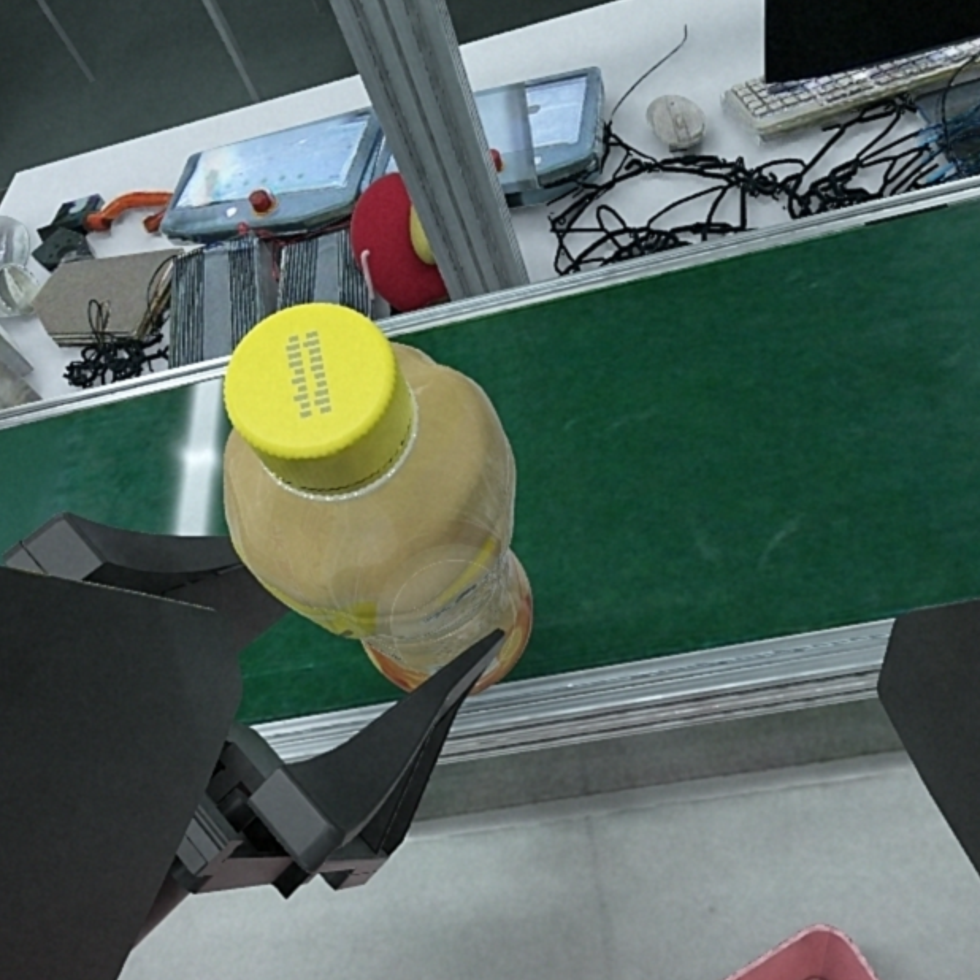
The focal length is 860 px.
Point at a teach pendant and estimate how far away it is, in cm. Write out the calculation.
Location: (329, 154)
Endpoints: (163, 216), (377, 158)
Size in the image = sqrt((377 - 163)^2 + (216 - 158)^2) = 222 px
Real size ≈ 28.9 cm
Distance = focal length * real size / size in the image = 860 * 28.9 / 222 = 112.0 cm
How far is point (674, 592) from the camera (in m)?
0.404
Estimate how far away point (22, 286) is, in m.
1.262
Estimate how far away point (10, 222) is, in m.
1.432
